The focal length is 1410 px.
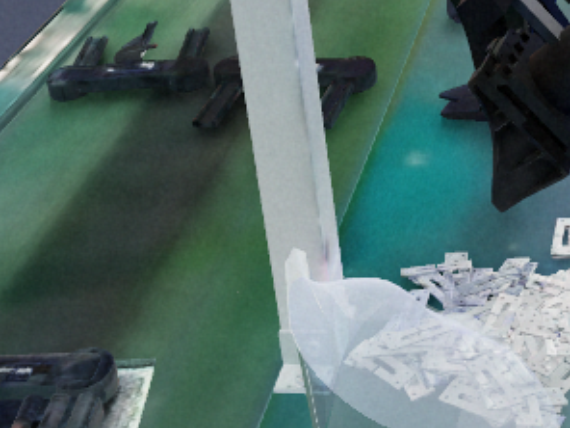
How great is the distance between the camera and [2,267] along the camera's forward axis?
124.7cm

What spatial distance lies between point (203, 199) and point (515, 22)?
329 millimetres

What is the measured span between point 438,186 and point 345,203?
0.09 m

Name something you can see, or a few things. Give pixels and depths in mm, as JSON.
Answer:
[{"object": "black bracket assembly", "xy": [72, 87], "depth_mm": 1531}]

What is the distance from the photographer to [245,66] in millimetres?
945

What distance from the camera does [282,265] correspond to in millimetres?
1019

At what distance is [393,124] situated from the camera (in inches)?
54.72

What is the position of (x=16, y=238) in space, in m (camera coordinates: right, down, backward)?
(-0.241, 0.021, -1.289)

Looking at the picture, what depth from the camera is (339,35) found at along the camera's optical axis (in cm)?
160.5

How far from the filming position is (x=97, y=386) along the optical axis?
1037mm

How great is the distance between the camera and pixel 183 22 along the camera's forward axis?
5.588 ft

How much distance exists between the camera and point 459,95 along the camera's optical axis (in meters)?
1.38

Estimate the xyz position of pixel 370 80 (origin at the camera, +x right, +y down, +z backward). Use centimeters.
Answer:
(8.9, -13.9, -146.3)

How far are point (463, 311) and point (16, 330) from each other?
0.36m

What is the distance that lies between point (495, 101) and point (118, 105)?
1.975ft
